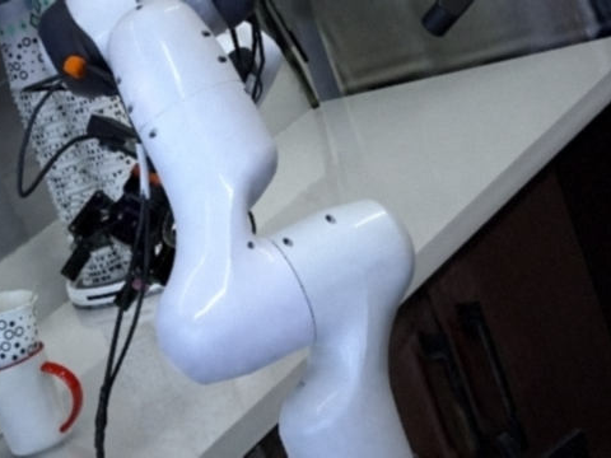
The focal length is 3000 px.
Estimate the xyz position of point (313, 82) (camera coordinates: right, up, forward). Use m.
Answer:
(0.013, 0.237, 4.838)

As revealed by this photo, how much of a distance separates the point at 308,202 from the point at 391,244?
1.44 meters

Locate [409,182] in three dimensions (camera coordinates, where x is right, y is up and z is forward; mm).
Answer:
(142, 64, 4105)

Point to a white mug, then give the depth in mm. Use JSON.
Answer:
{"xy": [9, 392], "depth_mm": 3451}

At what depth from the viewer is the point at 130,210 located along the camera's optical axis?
132.09 inches

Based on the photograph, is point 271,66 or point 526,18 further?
point 526,18

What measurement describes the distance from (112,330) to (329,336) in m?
1.17

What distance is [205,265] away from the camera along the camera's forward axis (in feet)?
8.93

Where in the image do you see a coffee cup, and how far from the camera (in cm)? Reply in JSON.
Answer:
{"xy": [7, 317], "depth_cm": 343.3}

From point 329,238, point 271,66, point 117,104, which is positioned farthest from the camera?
point 117,104

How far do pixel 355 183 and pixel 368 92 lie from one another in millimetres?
574

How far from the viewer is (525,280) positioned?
13.196 ft

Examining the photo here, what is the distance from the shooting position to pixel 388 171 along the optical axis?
4.21m

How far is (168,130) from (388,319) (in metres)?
0.27

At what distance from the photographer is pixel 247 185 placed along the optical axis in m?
2.75

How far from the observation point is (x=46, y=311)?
408.1 centimetres

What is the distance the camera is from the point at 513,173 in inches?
158.18

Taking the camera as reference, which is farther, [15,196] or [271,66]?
[15,196]

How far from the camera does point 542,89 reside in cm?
436.1
